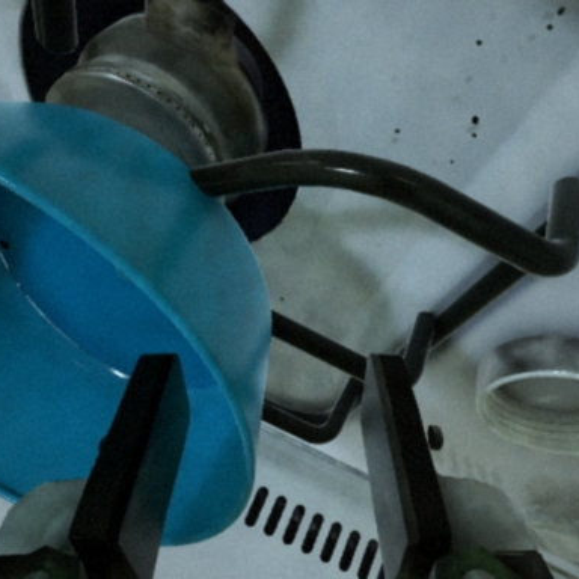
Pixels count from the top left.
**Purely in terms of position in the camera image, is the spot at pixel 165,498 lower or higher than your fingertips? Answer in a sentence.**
In the camera image, the spot at pixel 165,498 appears lower than the fingertips.

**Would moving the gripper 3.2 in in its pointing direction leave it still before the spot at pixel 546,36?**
no

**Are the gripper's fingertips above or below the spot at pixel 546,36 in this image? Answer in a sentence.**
In the image, the gripper's fingertips are below the spot at pixel 546,36.

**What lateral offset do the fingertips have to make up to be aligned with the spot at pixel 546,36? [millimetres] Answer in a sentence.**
Compared with the fingertips, the spot at pixel 546,36 sits off to the side by 61 mm right.

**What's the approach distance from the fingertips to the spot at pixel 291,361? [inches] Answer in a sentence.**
Looking down the gripper's axis, the fingertips are behind the spot at pixel 291,361 by 3.7 in.

